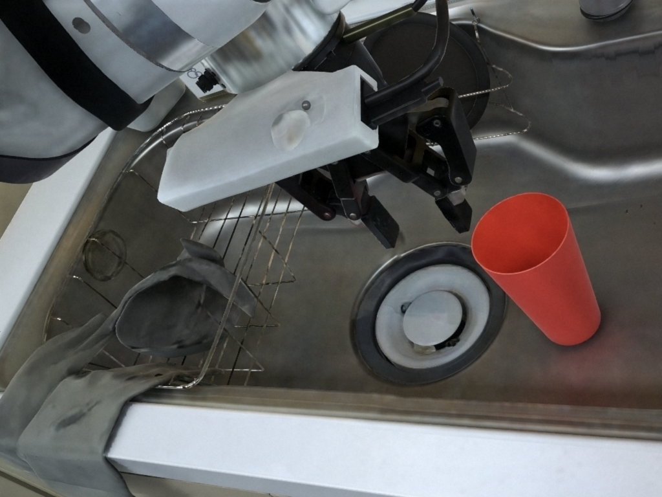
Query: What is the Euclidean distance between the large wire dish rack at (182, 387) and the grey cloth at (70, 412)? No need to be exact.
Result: 12 centimeters
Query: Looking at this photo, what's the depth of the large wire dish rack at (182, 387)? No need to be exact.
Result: 70 centimeters
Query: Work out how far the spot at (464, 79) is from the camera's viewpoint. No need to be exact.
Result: 84 centimeters
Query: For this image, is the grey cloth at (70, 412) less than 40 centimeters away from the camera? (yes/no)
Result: No
